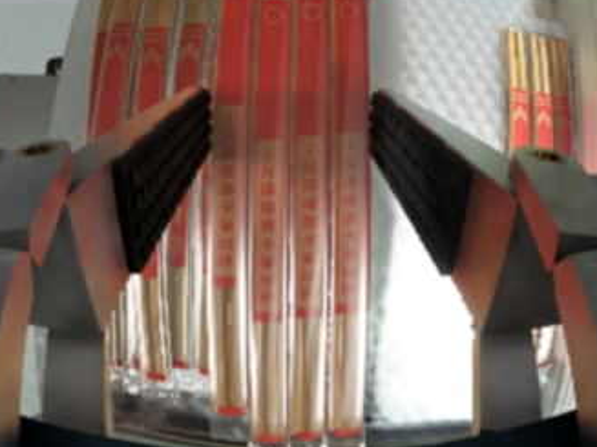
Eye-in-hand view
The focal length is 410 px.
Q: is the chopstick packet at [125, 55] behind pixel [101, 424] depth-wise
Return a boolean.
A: True
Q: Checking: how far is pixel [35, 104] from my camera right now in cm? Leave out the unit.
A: 81.0
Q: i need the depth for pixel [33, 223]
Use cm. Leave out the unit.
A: 3.0
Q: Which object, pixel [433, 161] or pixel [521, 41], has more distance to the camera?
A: pixel [521, 41]
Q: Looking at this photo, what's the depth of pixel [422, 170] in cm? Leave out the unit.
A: 7.8
